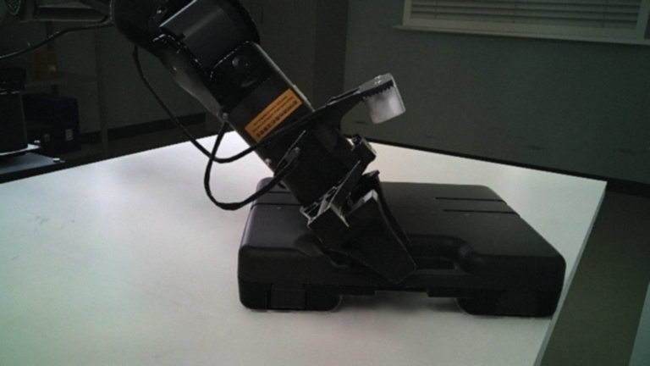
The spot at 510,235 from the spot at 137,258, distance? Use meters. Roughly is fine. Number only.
0.35
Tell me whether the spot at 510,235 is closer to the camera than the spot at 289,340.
No.
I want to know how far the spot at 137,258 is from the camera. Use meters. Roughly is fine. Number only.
0.54
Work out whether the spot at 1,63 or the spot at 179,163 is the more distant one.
spot at 179,163
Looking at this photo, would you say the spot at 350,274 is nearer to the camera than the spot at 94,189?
Yes.
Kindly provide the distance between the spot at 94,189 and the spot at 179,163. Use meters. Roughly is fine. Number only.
0.17
